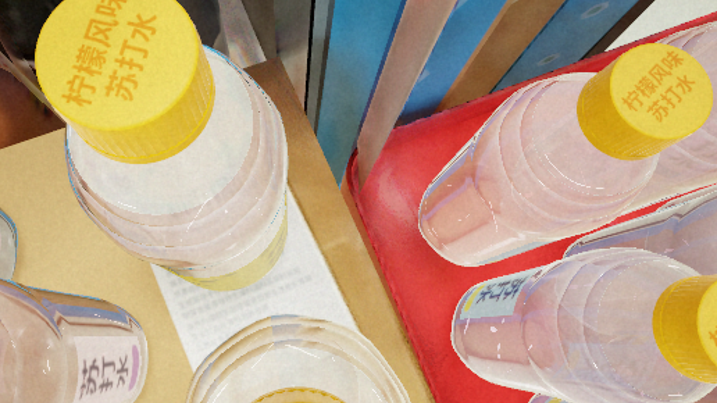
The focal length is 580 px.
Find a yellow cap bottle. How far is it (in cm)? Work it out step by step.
Location: (498, 204)
Edges: (484, 123), (573, 236)
Apparent size = √((573 - 484)² + (236 - 123)²) = 144 px
Real size ≈ 5.6 cm
Depth = focal length · real size / apparent size = 580 · 5.6 / 144 = 22.6 cm
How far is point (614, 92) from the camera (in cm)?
16.7
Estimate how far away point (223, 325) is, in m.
0.290
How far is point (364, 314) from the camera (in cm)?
29.1
